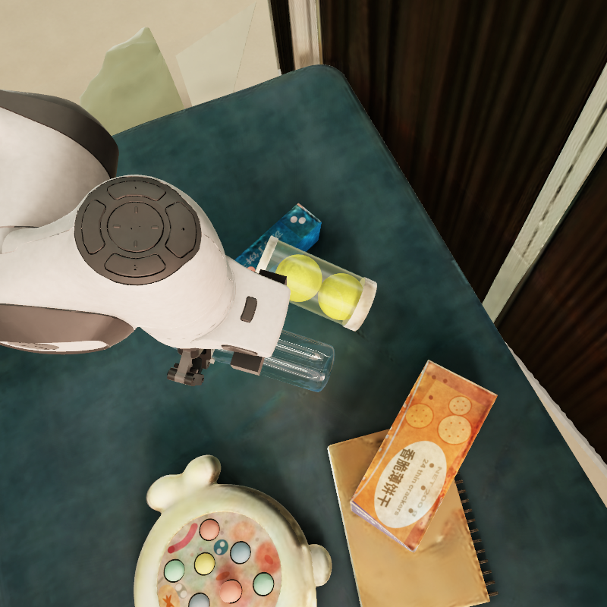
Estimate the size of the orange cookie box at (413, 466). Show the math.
Physical size ≈ 20.4 cm
Edges: (380, 530), (461, 376)
Size in the image = √((461 - 380)² + (530 - 376)²) = 174 px
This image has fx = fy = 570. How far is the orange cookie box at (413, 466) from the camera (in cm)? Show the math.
Distance from the camera = focal length · physical size / size in the image = 570 · 20.4 / 174 = 66.8 cm
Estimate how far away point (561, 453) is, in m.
0.72
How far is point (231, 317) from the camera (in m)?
0.47
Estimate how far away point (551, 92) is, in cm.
80.9
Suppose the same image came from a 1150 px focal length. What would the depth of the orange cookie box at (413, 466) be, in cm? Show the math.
Distance from the camera = focal length · physical size / size in the image = 1150 · 20.4 / 174 = 134.8 cm
